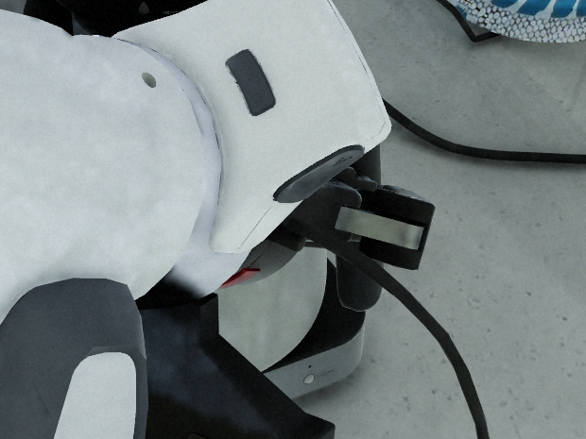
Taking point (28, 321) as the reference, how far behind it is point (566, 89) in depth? 644 millimetres
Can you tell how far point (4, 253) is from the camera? 364 millimetres
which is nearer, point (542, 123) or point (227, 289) Point (227, 289)
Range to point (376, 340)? 810 millimetres
